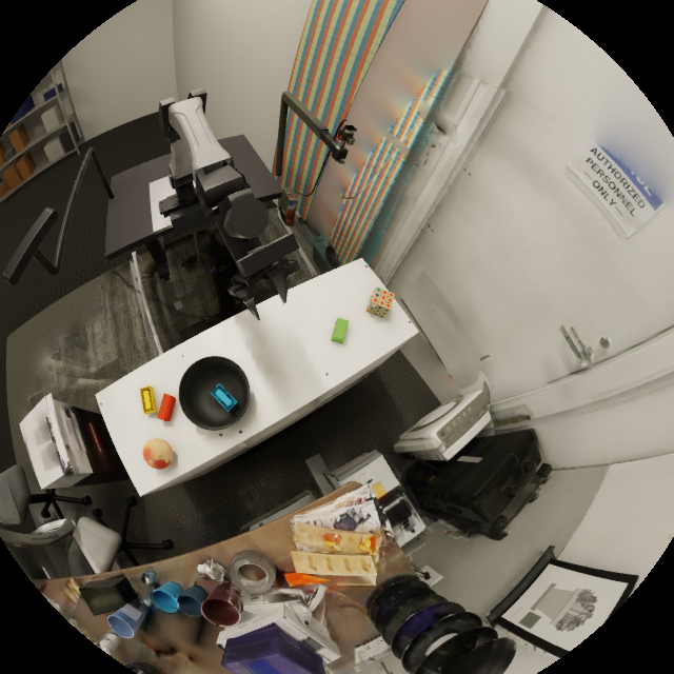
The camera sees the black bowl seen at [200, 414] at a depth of 55.7cm.
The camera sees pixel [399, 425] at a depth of 137.2cm.
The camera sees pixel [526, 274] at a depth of 69.9cm.
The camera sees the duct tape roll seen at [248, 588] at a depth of 43.9cm.
